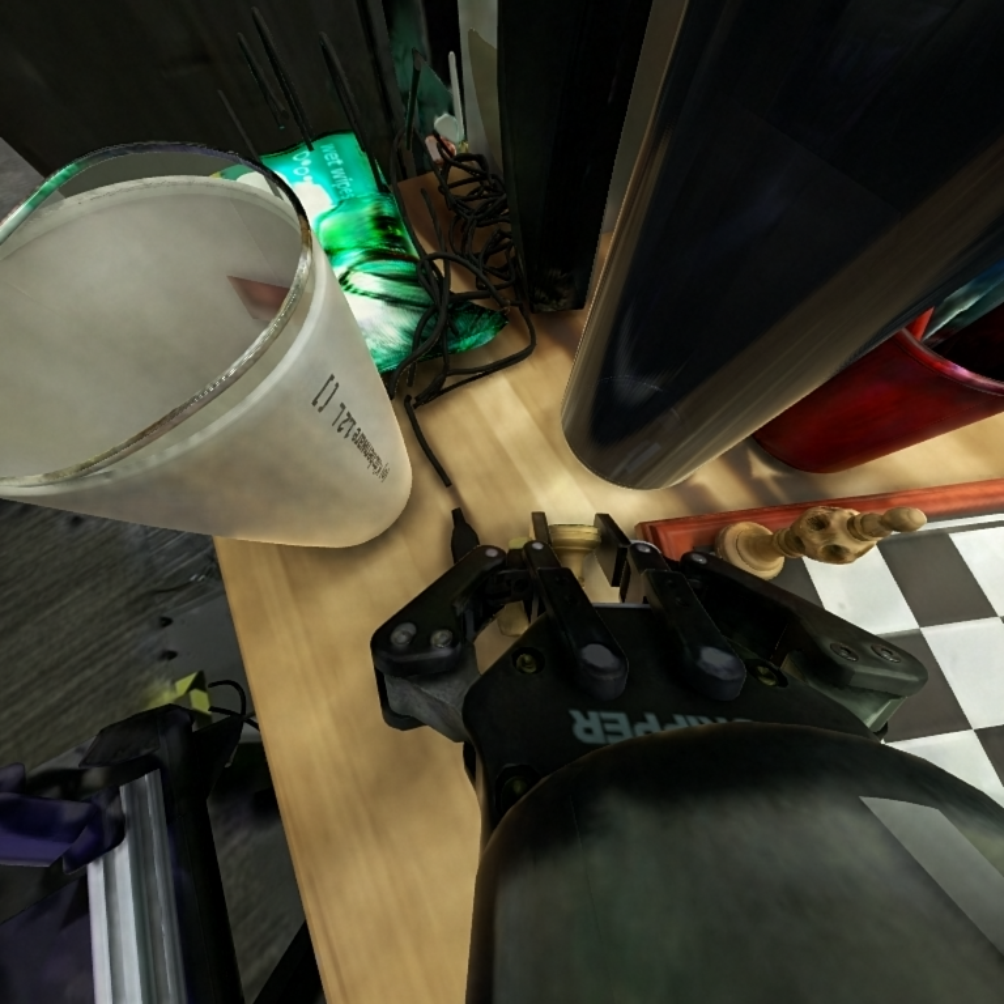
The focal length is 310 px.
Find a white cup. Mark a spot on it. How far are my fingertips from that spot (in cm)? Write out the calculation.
Where the fingertips would meet: at (569, 528), depth ≈ 16.7 cm
White cup: at (228, 421), depth ≈ 6.2 cm
Ahead = object depth − fingertip depth = 6.2 − 16.7 = -10.5 cm
Right of the fingertips ≈ -9.1 cm
Down from the fingertips ≈ -3.0 cm
Straight-line distance = √(ahead² + right² + down²) = √((-10.5)² + (-9.1)² + (-3.0)²) = 14.2 cm
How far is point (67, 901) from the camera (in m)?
0.216
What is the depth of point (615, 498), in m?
0.183
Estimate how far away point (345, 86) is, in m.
0.151
